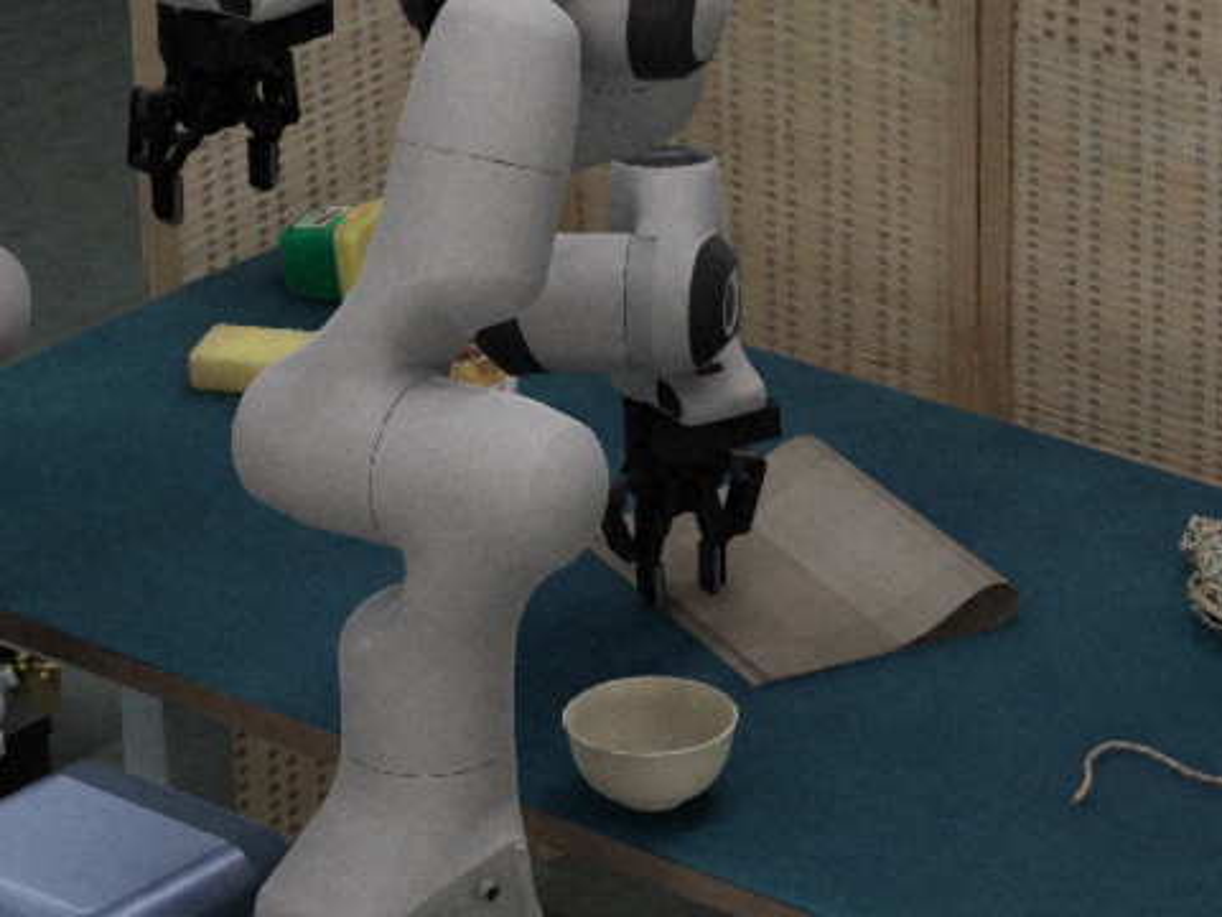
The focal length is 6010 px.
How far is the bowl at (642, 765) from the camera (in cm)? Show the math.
Physical size ≈ 10.8 cm
Edge pixels: (570, 743), (730, 743)
Size in pixels = 730 - 570 = 160 px
Depth = focal length × physical size / size in pixels = 6010 × 10.8 / 160 = 405.7 cm
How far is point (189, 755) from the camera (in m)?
4.829
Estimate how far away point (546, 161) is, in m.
3.725
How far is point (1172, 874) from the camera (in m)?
3.980
